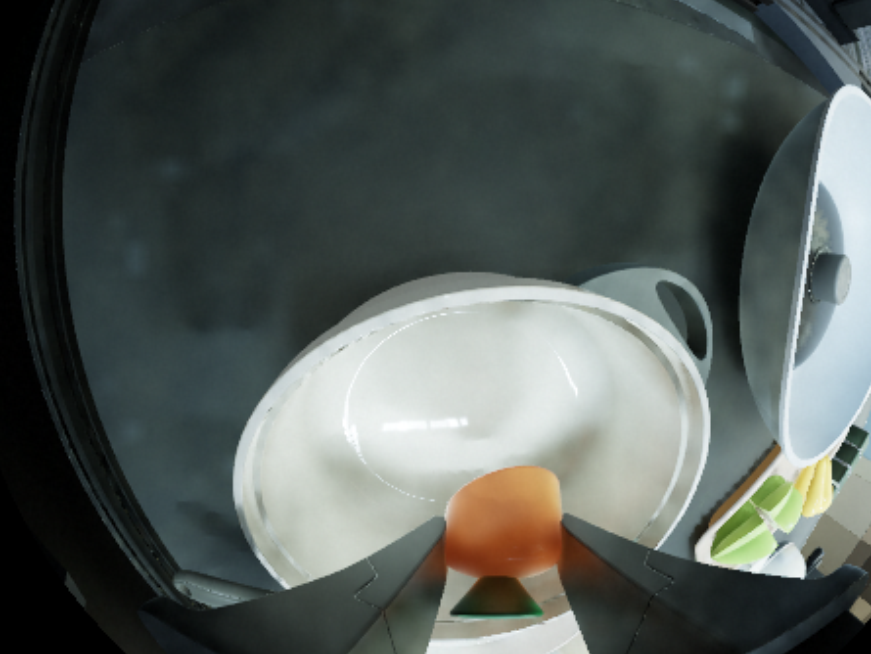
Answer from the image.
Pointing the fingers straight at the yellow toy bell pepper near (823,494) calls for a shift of 0.283 m to the right and 0.114 m down.
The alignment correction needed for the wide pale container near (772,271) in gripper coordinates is 0.094 m to the right and 0.072 m up.
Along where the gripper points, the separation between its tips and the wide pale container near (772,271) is 0.011 m.
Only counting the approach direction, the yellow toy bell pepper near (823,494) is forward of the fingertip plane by 0.079 m.
